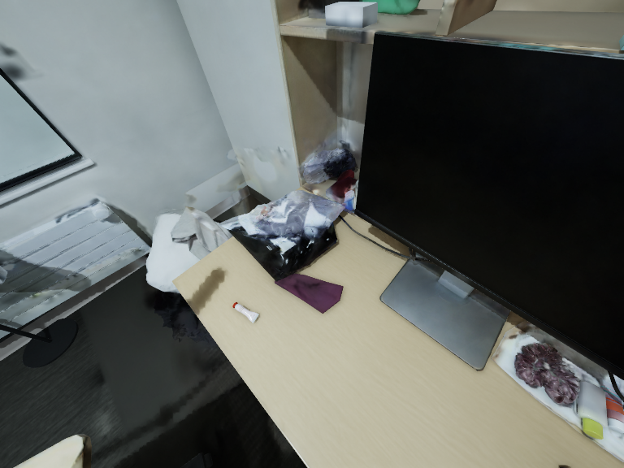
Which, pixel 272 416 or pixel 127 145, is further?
pixel 127 145

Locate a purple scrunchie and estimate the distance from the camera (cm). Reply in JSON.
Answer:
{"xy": [524, 364], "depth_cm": 47.0}

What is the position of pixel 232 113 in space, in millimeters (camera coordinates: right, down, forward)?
(-500, -761, 1450)

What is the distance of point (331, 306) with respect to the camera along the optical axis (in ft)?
1.96

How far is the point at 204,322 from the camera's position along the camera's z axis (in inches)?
23.83

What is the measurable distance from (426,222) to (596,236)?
20.2 centimetres

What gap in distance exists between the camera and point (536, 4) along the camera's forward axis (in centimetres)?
40.9

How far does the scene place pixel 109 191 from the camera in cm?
133.4

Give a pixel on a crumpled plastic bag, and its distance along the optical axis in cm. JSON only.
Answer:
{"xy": [292, 257], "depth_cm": 66.6}

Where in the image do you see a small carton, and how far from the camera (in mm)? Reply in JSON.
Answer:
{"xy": [349, 11], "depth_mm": 444}

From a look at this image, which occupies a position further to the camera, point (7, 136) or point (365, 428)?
point (7, 136)

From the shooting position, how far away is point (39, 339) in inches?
51.99

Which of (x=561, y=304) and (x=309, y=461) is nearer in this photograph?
(x=561, y=304)

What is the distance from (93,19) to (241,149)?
0.87 meters

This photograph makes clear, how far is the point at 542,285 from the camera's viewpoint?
1.119 ft

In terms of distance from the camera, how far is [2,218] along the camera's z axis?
3.563ft

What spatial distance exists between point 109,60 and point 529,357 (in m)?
1.87

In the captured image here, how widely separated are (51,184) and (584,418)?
2.02 meters

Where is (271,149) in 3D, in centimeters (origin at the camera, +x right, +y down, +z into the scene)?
(-24.3, -51.3, 138.8)

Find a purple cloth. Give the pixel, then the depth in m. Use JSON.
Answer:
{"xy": [322, 299], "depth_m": 0.607}

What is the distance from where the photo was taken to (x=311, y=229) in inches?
27.85
